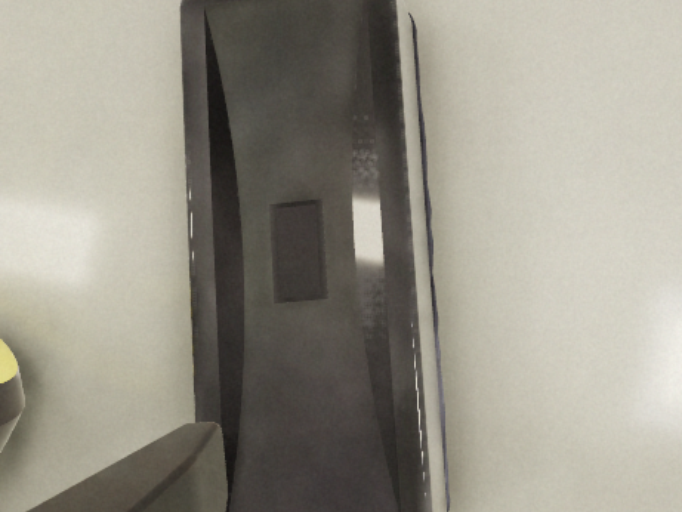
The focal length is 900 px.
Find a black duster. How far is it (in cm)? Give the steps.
Pixel: (289, 130)
Endpoints: (189, 268), (433, 251)
Apparent span = √((433 − 189)² + (268 − 251)²) = 245 px
Real span ≈ 5.4 cm
Distance from the camera = focal length × real span ÷ apparent span = 900 × 5.4 ÷ 245 = 19.8 cm
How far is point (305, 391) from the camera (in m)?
0.183
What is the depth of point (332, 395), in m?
0.182
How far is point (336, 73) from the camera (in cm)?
18.9
